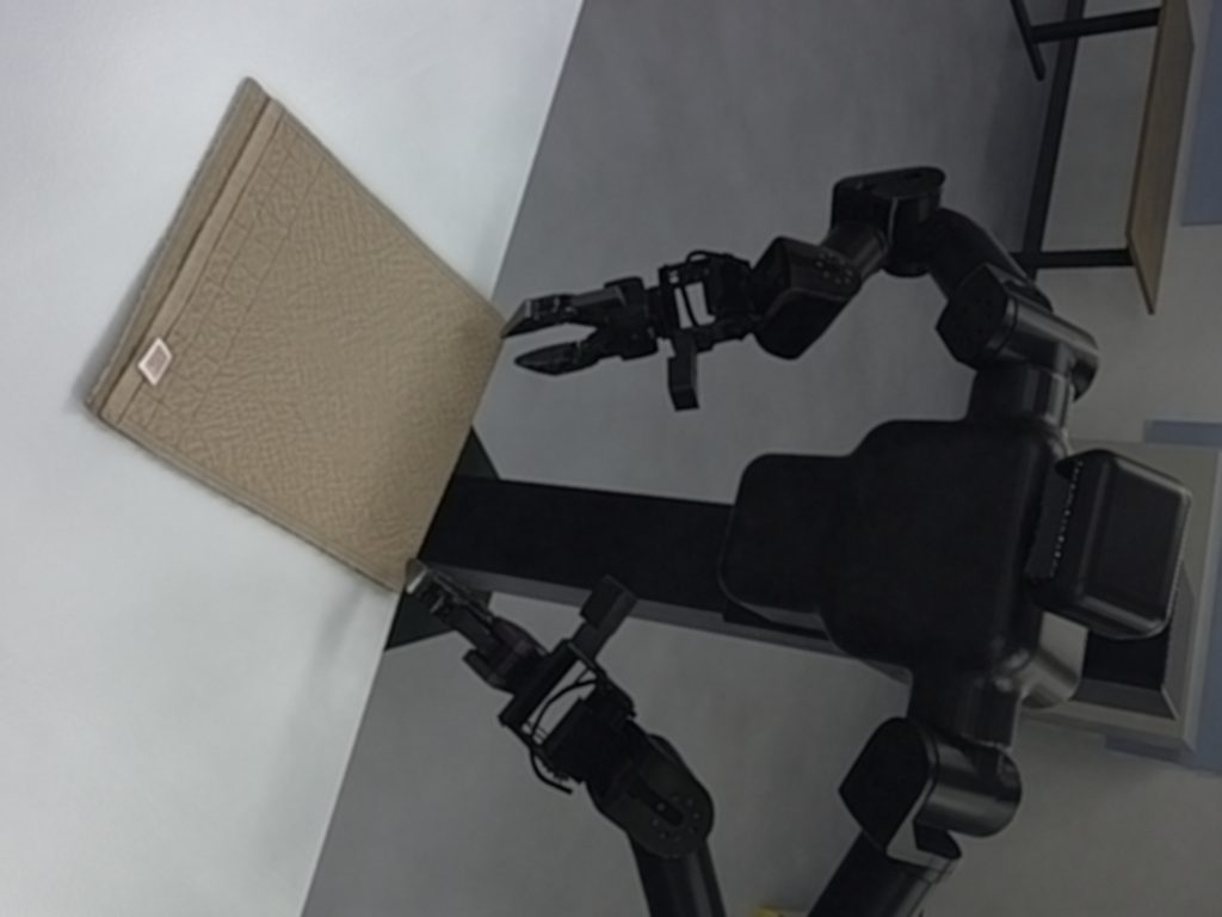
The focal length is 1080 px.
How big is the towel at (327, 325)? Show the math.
Physical size ≈ 33.4 cm
Edge pixels: (236, 503), (388, 209)
Size in pixels = √((388 - 236)² + (503 - 209)²) = 331 px
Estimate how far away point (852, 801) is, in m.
1.005
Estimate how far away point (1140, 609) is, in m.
0.904
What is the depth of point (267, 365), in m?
0.980
